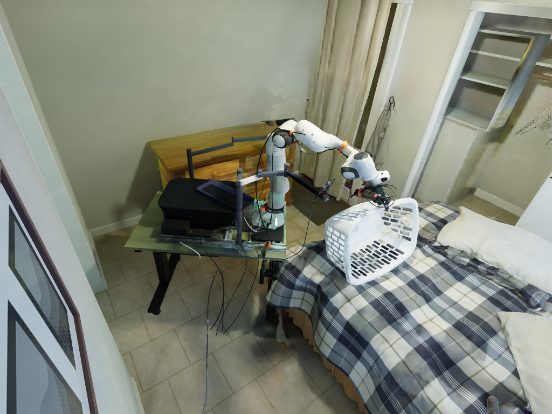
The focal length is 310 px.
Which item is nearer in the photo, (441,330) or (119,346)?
(441,330)

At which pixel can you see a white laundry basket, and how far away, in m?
(361, 217), 1.581 m

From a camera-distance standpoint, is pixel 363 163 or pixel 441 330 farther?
pixel 441 330

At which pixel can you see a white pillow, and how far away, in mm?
(524,260), 1700 mm

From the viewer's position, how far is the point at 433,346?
1.510 meters

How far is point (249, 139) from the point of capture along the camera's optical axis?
2.330 metres

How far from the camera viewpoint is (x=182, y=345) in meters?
2.126

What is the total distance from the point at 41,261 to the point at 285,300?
1.613 meters

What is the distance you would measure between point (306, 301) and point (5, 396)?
72.80 inches

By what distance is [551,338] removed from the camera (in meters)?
1.413

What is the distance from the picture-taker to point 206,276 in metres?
2.638

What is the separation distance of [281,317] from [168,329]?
83.2cm

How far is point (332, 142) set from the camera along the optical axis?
1.592 m

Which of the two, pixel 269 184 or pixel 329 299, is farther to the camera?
pixel 269 184

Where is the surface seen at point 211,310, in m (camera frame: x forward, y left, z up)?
(2.370, 0.499, -0.800)

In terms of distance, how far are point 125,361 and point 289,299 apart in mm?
1152

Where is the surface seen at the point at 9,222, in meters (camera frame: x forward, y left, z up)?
(0.454, 0.395, -0.024)

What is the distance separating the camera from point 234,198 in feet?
6.470

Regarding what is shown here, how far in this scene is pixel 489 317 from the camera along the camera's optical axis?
1638 mm

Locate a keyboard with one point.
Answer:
[221, 190]
